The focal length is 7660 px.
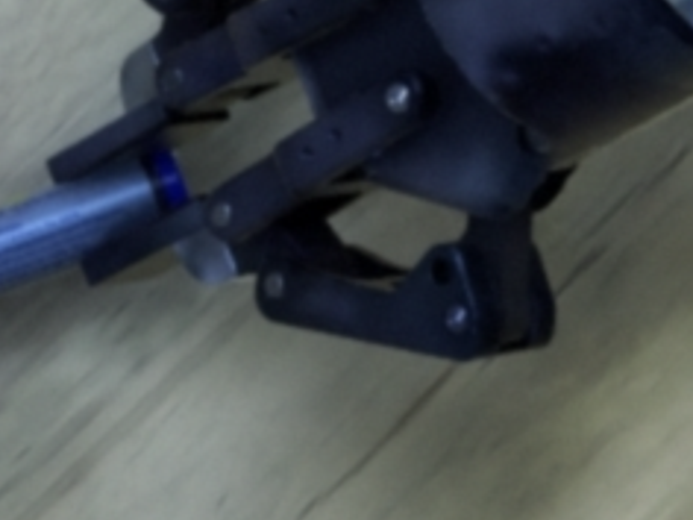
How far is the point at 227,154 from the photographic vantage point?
1.65 metres

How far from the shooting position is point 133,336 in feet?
5.38

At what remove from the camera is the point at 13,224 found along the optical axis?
5.277 feet

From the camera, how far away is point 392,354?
1642 mm

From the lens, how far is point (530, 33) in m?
1.51

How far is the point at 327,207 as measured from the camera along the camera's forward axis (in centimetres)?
159.5

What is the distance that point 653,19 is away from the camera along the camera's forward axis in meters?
1.49

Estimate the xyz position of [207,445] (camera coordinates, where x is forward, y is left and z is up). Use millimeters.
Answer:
(1635, 30, -39)

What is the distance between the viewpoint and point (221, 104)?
5.257 ft

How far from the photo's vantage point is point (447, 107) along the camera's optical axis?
1547mm
